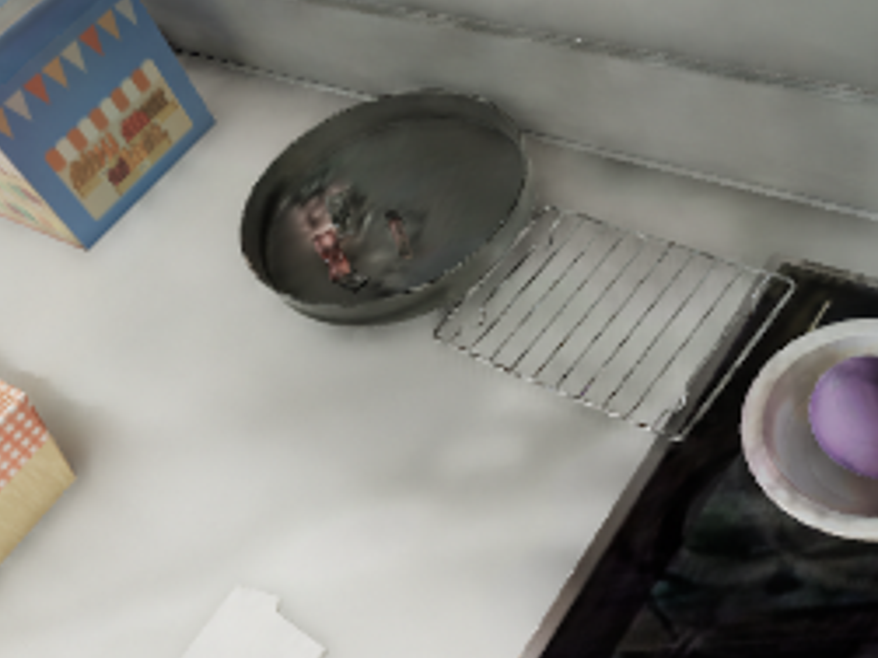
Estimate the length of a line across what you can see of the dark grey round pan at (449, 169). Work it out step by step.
Physical span ≈ 25.8 cm
Edge pixels: (255, 277), (524, 142)
Span in pixels = √((524 - 255)² + (277 - 142)²) = 301 px
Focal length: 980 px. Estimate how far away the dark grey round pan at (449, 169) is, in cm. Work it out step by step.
Depth = focal length · physical span / span in pixels = 980 · 25.8 / 301 = 84.0 cm
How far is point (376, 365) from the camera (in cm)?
76.7
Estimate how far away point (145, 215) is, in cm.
94.4
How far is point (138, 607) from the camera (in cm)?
69.4
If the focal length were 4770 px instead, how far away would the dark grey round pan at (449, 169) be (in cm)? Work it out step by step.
Depth = focal length · physical span / span in pixels = 4770 · 25.8 / 301 = 408.9 cm
